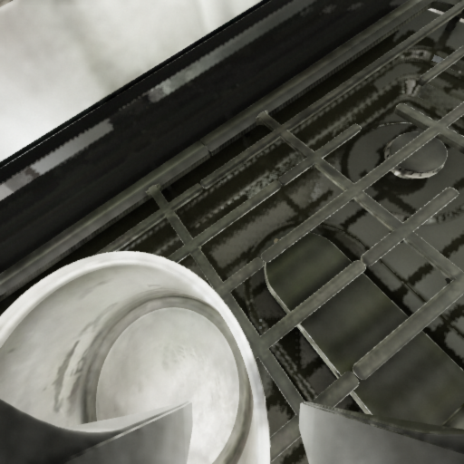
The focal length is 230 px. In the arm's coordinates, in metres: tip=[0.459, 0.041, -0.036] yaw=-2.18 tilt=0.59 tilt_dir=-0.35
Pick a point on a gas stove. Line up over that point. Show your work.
Gas stove: at (294, 92)
Going straight down, the gripper lands at: (253, 391)
Gap right in the picture ≈ 0.054 m
Gap up in the picture ≈ 0.285 m
Picture right, in the arm's axes = (cos(yaw), sin(yaw)) = (cos(-2.18), sin(-2.18)) = (-0.572, -0.820)
Picture up, in the arm's axes = (-sin(yaw), cos(yaw)) = (0.820, -0.572)
Move = gap right * picture right + gap up * picture up = 0.054 * (-0.572, -0.820) + 0.285 * (0.820, -0.572) = (0.203, -0.207) m
Goal = tip + move = (0.459, 0.041) + (0.203, -0.207) = (0.662, -0.166) m
Length of the move = sqrt(0.203^2 + (-0.207)^2) = 0.290 m
Already lined up (within 0.02 m)? 0.290 >= 0.02, so no
